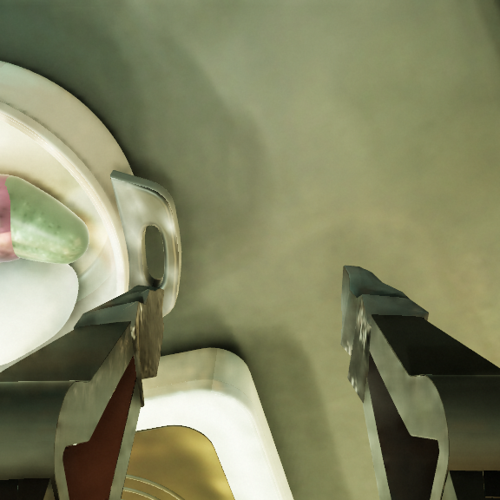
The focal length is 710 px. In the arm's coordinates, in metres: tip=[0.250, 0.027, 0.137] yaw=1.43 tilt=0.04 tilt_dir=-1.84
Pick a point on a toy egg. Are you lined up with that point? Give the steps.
Toy egg: at (43, 301)
Going straight down, the gripper lands at: (260, 174)
Offset right in the image ≈ -0.077 m
Offset up in the image ≈ -0.037 m
Image right, in the arm's axes = (cos(yaw), sin(yaw)) = (cos(1.43), sin(1.43)) = (0.140, 0.990)
Image up, in the arm's axes = (-sin(yaw), cos(yaw)) = (-0.990, 0.140)
Move = offset right * image right + offset up * image up = -0.077 * (0.140, 0.990) + (-0.037) * (-0.990, 0.140) = (0.026, -0.081) m
Target = tip + move = (0.250, 0.027) + (0.026, -0.081) = (0.276, -0.054) m
Distance to move = sqrt(0.026^2 + (-0.081)^2) = 0.085 m
Lined up (within 0.02 m)? 0.085 >= 0.02, so no
